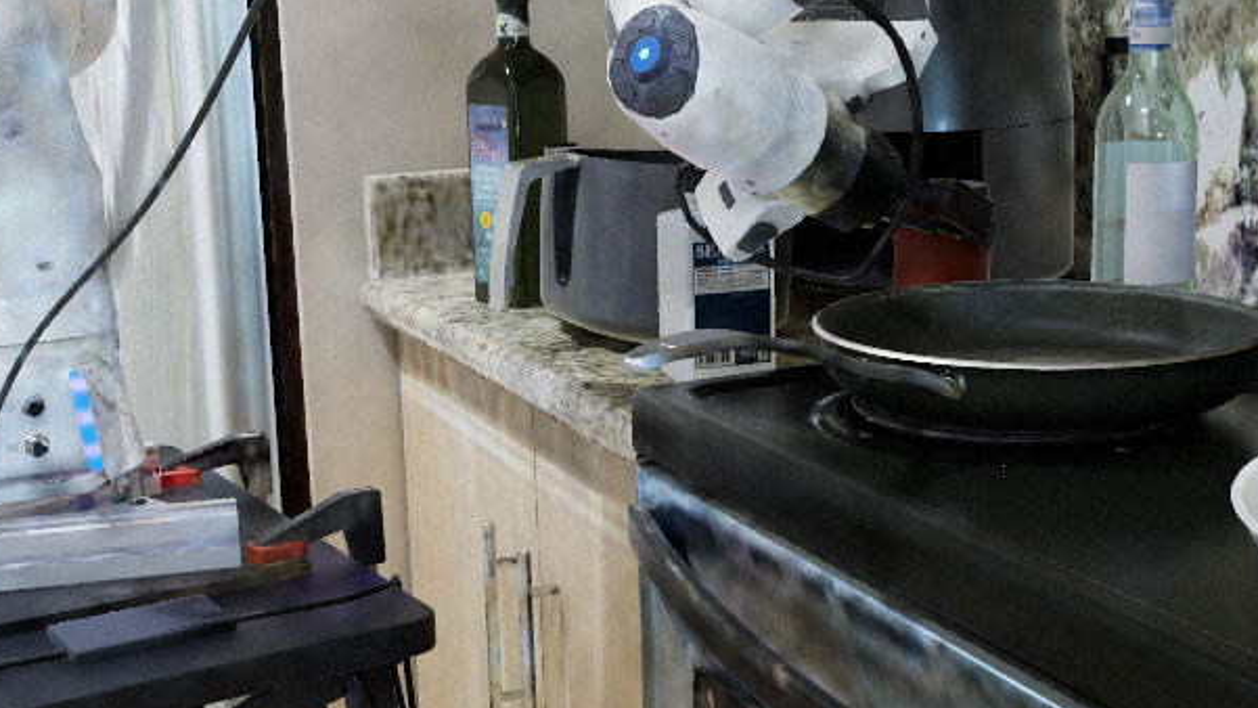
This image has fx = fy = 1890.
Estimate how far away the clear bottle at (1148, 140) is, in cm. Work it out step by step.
Real size ≈ 7.5 cm
Endpoints: (1094, 138), (1199, 142)
Apparent size = sqrt((1199 - 1094)^2 + (142 - 138)^2) = 105 px
Distance = focal length * real size / apparent size = 1890 * 7.5 / 105 = 135.0 cm
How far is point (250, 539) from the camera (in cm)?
144.2
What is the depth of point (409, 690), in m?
1.396
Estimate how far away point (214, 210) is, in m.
1.932
